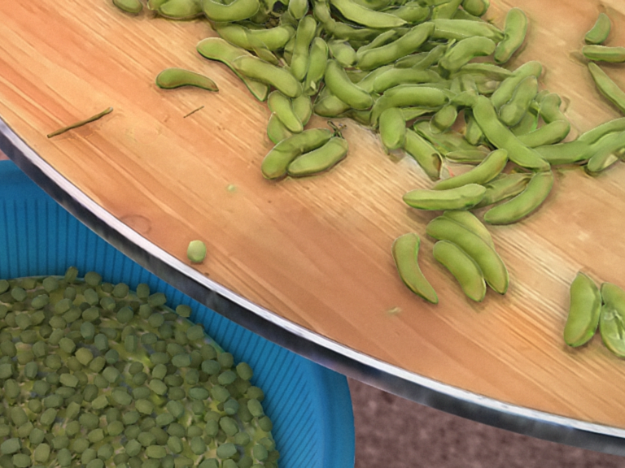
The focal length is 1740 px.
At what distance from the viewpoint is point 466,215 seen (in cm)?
99.3

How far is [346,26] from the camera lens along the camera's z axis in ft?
3.49

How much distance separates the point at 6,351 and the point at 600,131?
1.514 feet

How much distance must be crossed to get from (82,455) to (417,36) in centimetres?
38.0

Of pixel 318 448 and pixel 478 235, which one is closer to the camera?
pixel 478 235

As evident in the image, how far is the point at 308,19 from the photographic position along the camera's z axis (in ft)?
3.46

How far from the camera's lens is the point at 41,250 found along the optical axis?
1.27 meters

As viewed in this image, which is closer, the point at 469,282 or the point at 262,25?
the point at 469,282

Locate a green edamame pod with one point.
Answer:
(276,79)

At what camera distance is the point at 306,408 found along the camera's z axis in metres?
1.17

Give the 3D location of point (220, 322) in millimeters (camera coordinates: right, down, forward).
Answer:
(-66, 63, 1248)

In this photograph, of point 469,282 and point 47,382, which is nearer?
point 469,282

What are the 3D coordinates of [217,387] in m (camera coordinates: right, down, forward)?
(-0.067, 0.108, 1.223)

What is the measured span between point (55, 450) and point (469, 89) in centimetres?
39.6

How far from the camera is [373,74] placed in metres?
1.04

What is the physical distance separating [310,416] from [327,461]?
0.181 ft

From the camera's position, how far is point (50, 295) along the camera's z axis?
4.180 ft

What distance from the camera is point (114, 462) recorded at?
3.937ft
